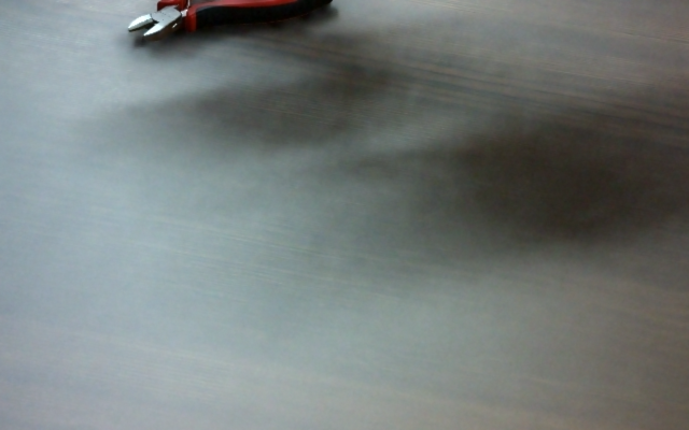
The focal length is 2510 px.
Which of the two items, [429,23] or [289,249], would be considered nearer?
[289,249]

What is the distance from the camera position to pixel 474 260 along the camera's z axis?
1.081m

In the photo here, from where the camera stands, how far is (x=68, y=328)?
1.022 m

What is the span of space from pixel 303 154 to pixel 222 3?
13.2 centimetres

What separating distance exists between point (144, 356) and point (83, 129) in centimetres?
18.4

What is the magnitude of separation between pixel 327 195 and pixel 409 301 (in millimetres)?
90

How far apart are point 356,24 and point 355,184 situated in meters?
0.157

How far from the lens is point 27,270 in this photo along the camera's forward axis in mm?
1057

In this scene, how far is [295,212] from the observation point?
43.60 inches

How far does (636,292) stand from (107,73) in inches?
11.61

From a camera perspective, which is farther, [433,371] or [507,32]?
[507,32]

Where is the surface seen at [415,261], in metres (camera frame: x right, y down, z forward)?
(0.030, 0.020, 1.078)

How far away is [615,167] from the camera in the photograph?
1.155 meters

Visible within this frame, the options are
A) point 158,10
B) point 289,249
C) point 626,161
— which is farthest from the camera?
point 158,10

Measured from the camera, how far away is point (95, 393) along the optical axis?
0.985 meters

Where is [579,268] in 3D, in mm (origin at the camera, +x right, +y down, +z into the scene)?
(101, 23, 1080)

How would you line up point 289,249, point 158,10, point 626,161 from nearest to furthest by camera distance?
point 289,249 → point 626,161 → point 158,10

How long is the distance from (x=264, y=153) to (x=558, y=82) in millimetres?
163

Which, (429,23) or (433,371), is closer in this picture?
(433,371)

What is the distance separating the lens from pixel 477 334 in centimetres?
103.3

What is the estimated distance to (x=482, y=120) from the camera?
3.891ft

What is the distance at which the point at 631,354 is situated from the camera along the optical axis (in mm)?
1027

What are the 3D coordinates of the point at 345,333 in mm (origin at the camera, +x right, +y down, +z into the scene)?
(0, 49, 1029)
